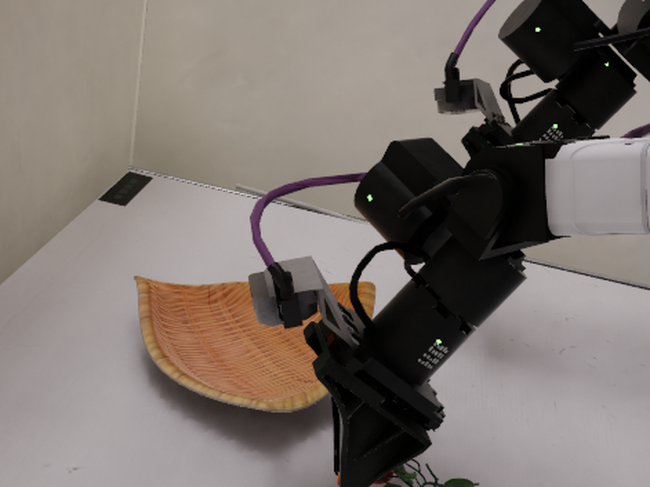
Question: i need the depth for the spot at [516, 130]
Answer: Roughly 873 mm from the viewpoint.

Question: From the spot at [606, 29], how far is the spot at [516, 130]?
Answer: 118 mm or so.

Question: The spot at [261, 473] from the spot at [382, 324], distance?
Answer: Around 175 mm.

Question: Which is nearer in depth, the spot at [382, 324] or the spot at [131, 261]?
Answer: The spot at [382, 324] sits closer.

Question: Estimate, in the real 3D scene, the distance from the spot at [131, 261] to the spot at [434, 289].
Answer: It's about 479 mm.

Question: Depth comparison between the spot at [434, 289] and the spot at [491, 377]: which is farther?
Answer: The spot at [491, 377] is the farther one.

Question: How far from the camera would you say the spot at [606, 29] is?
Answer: Looks like 815 mm.

